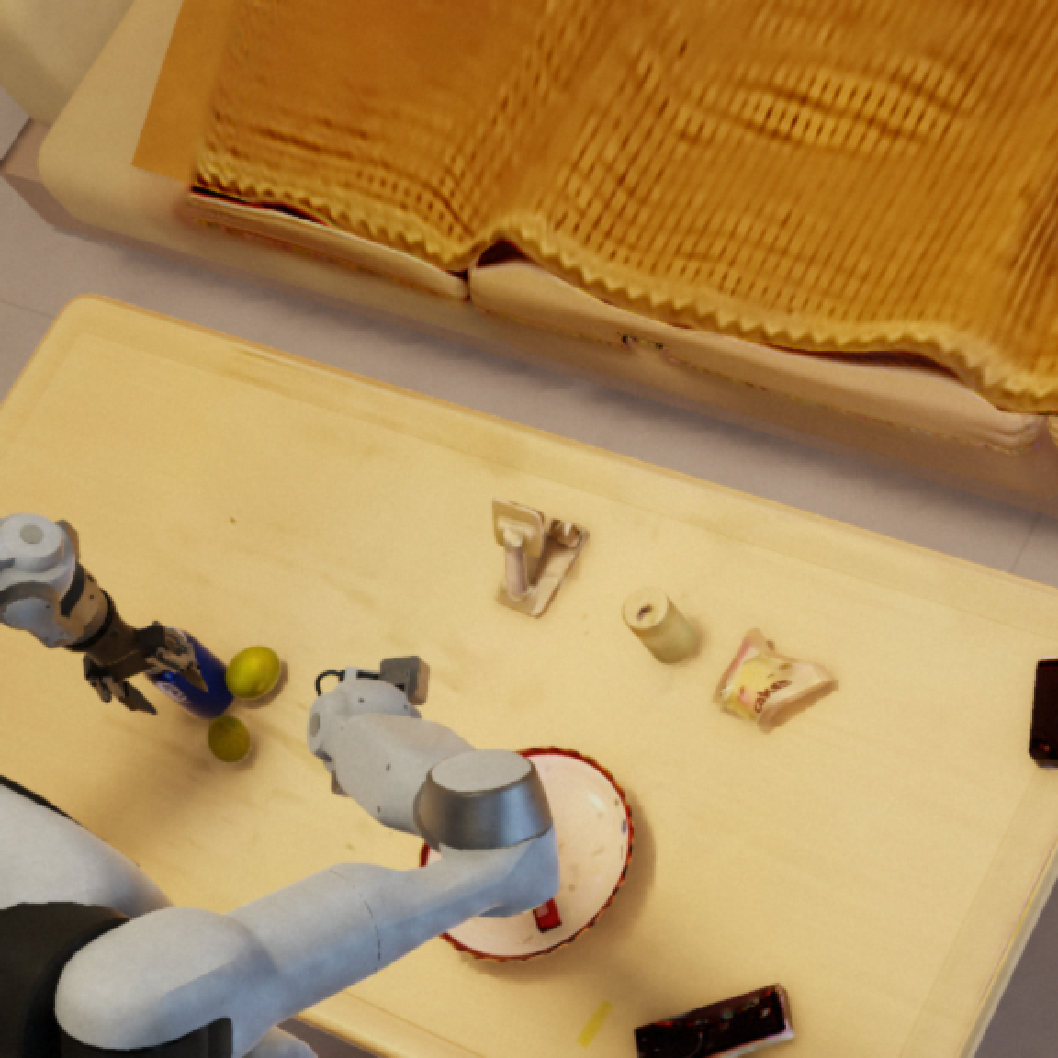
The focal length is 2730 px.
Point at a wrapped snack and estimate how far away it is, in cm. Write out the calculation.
Pixel: (759, 693)
Edges: (753, 721), (789, 657)
Apparent size = √((789 - 753)² + (721 - 657)²) = 73 px
Physical size ≈ 7.3 cm
Distance from the camera = focal length × physical size / apparent size = 2730 × 7.3 / 73 = 273.0 cm
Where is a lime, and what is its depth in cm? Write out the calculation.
Pixel: (241, 680)
Edges: (231, 693), (273, 651)
Apparent size = √((273 - 231)² + (693 - 651)²) = 59 px
Physical size ≈ 6.3 cm
Distance from the camera = focal length × physical size / apparent size = 2730 × 6.3 / 59 = 291.5 cm
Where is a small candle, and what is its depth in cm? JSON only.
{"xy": [649, 603], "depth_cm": 274.9}
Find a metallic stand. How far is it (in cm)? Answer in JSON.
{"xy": [546, 550], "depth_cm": 291.8}
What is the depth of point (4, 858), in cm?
197.0
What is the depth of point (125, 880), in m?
2.007
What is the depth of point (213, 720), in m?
2.919
